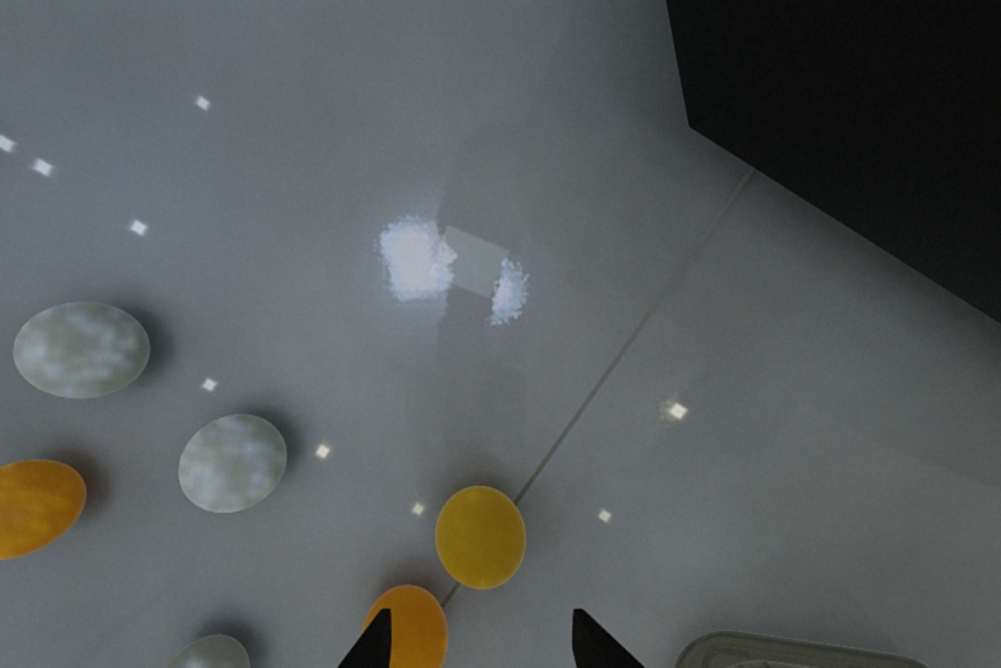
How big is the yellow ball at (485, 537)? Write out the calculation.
True size ≈ 3.8 cm
Edge pixels: (435, 537), (525, 537)
Size in the image = 525 - 435 = 90 px
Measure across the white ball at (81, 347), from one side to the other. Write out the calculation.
True size ≈ 3.9 cm
Edge pixels: (81, 301), (81, 398)
Size in the image = 398 - 301 = 97 px
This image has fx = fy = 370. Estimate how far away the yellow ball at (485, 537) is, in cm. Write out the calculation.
Depth = focal length * true size / size in the image = 370 * 3.8 / 90 = 15.6 cm
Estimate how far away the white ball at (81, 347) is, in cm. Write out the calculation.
Depth = focal length * true size / size in the image = 370 * 3.9 / 97 = 14.9 cm
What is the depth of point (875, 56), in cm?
8.0
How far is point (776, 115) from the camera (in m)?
0.11
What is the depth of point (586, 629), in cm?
10.5
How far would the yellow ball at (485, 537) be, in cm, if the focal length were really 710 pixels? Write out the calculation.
Depth = focal length * true size / size in the image = 710 * 3.8 / 90 = 30.0 cm
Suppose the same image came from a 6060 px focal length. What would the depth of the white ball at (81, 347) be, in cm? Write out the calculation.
Depth = focal length * true size / size in the image = 6060 * 3.9 / 97 = 243.6 cm
